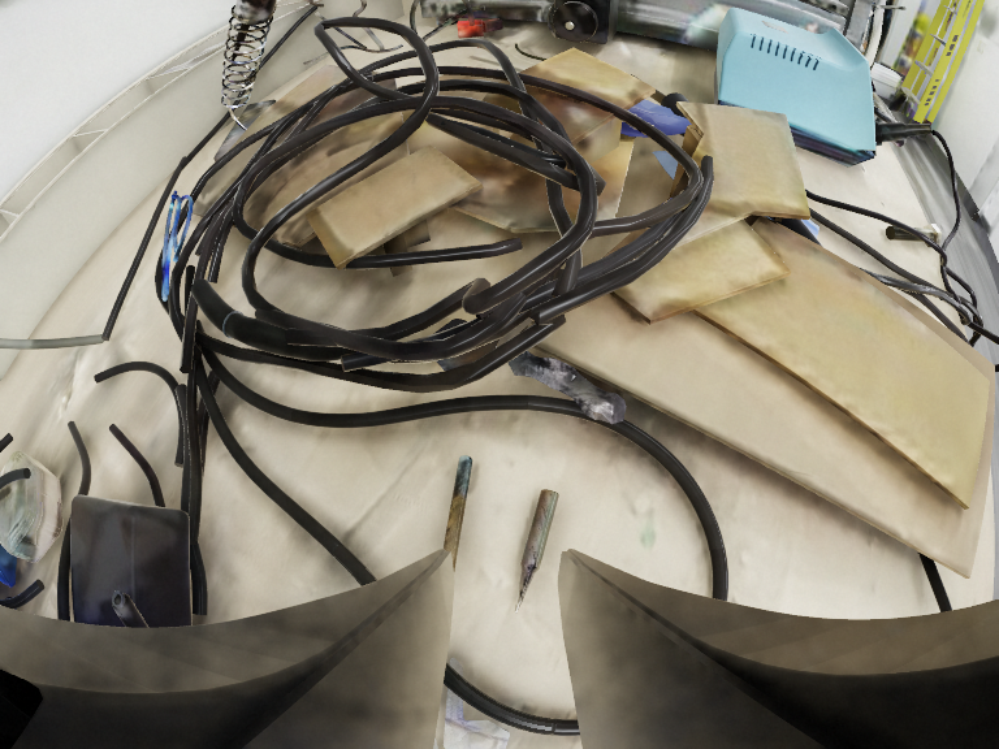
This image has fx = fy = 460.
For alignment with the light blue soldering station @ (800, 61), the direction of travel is right.
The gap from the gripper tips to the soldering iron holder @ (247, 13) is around 323 mm.
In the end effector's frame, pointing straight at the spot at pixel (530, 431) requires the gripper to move down.
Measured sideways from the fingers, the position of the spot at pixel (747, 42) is 173 mm right.
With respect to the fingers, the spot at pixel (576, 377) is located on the right.
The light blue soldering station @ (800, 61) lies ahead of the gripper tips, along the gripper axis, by 238 mm.
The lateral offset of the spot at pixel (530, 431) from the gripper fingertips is 10 mm right.
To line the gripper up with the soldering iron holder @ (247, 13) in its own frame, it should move 157 mm left and 186 mm up.
